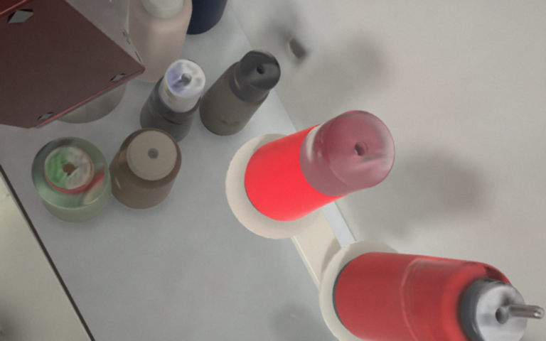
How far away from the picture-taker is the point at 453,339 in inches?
9.07

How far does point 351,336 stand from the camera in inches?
13.21

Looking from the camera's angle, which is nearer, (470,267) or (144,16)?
(470,267)

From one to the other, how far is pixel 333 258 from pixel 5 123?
23.3 cm

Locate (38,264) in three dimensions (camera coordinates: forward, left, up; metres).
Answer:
(0.328, 0.149, -0.060)

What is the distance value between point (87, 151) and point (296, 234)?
0.492 feet

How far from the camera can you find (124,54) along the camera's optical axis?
15.1 centimetres

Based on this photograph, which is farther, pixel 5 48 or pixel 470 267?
pixel 470 267

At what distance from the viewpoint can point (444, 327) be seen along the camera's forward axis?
232 mm

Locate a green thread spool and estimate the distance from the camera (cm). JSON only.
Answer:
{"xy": [71, 175], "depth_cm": 32.5}

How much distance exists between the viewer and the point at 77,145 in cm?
34.3

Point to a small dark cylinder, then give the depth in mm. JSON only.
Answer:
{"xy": [233, 89], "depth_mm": 397}

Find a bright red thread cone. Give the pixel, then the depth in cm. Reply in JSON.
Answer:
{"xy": [293, 177], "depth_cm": 27.4}

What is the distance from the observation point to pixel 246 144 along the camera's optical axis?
1.145 feet

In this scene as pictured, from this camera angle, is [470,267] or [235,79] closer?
[470,267]

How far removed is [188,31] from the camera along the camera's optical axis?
0.485 meters

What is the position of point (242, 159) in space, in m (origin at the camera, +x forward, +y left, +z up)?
(0.346, 0.021, 0.007)

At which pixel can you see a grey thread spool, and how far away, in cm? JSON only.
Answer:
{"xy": [178, 106], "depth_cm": 37.5}

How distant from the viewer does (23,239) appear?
0.328 metres

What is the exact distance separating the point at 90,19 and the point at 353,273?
0.772ft

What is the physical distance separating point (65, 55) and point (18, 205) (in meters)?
0.369
